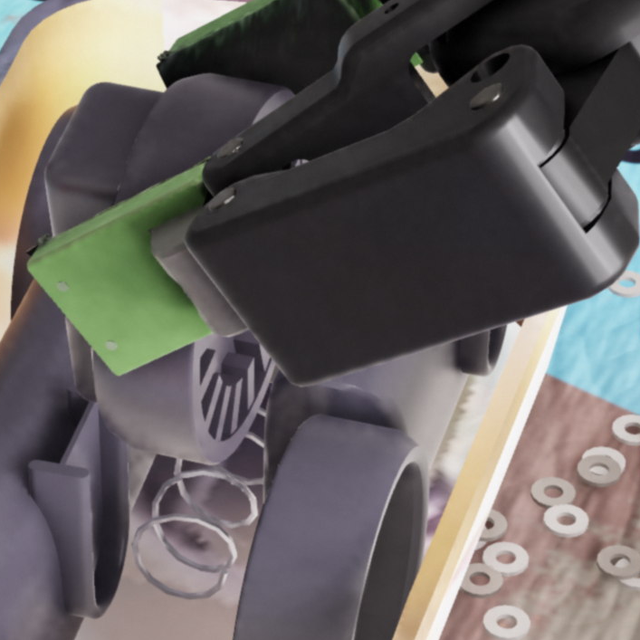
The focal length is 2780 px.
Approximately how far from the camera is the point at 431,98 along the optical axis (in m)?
0.389

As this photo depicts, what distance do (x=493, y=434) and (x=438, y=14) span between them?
0.433 ft

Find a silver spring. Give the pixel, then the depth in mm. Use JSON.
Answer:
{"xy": [214, 522], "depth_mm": 568}

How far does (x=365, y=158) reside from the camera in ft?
1.150

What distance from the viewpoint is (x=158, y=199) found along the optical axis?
1.310ft

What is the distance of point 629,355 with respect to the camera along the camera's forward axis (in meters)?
0.622

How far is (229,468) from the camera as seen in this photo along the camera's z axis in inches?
22.90

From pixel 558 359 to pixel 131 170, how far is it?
0.216m

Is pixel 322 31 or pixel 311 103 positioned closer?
pixel 311 103

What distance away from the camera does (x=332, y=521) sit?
47.7 cm

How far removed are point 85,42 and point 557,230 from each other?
0.950 ft

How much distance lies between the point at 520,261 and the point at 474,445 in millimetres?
150

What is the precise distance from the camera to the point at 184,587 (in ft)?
1.812

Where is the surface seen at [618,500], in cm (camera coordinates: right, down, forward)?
(6.3, 3.8, 58.2)

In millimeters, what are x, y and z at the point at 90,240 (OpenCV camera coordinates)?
(-34, -12, 407)

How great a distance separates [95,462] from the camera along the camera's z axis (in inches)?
20.02

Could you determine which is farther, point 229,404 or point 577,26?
point 229,404

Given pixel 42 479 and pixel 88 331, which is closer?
pixel 88 331
